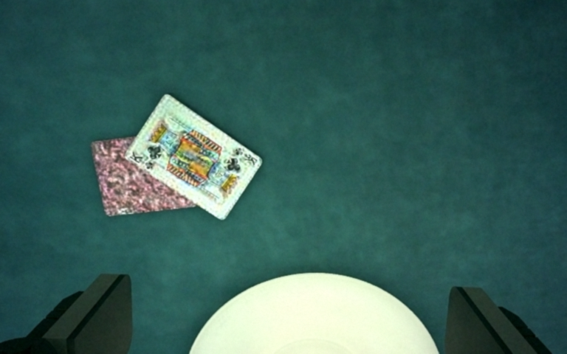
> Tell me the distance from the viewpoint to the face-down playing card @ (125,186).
15.5 inches
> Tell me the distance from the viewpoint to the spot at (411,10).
14.4 inches
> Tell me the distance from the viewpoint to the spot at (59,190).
15.6 inches
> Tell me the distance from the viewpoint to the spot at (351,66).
14.8 inches
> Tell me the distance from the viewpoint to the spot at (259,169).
15.4 inches
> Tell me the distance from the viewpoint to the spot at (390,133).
15.2 inches
